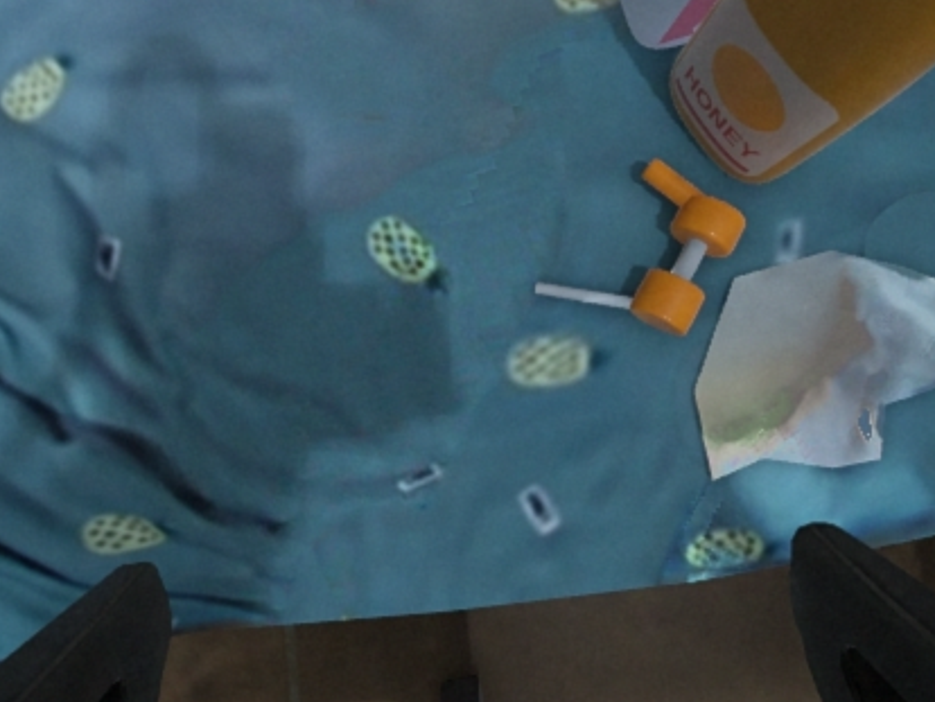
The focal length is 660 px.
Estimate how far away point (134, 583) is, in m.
0.090
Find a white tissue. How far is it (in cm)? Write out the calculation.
Location: (841, 346)
Edges: (819, 253), (858, 462)
Apparent size = sqrt((858 - 819)^2 + (462 - 253)^2) = 213 px
True size: about 10.5 cm
Depth = focal length * true size / apparent size = 660 * 10.5 / 213 = 32.5 cm
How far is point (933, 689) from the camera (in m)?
0.068
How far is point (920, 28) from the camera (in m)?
0.203
